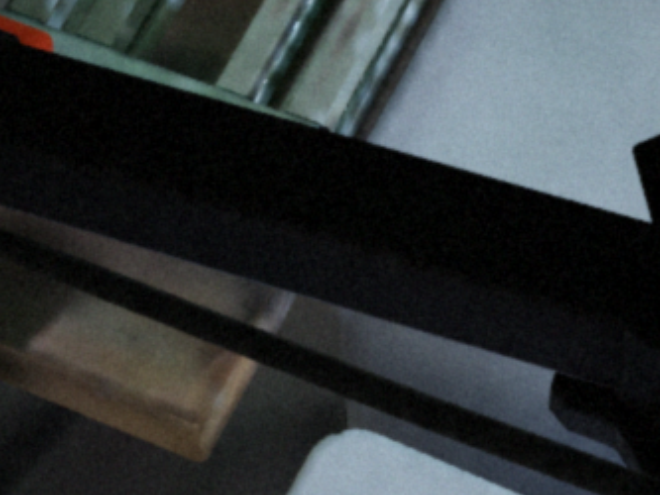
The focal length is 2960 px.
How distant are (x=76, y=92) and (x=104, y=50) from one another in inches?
18.60

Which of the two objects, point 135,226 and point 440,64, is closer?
point 135,226

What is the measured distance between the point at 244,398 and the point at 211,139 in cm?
147.9

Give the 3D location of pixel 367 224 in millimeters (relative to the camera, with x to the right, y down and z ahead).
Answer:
(6, -3, 450)

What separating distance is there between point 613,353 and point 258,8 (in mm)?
553

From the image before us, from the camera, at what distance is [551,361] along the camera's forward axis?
17.95 inches

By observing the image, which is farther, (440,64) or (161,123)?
(440,64)

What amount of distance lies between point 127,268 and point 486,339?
1.600ft

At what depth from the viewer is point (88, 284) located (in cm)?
40.8

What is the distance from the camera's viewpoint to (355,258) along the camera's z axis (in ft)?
1.481

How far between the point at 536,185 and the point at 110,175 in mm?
486

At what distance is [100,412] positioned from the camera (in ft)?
3.059

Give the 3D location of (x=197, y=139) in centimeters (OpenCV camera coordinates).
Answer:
(-2.1, -1.7, 45.9)

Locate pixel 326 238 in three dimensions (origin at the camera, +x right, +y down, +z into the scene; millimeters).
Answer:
(-1, -1, 450)

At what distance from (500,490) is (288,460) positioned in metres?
1.036

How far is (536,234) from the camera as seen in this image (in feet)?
1.468

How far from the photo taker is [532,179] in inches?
36.78

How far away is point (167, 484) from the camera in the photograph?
190.3 cm

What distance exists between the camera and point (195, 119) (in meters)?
0.461

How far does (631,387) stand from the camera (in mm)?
452

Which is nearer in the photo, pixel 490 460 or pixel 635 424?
pixel 635 424
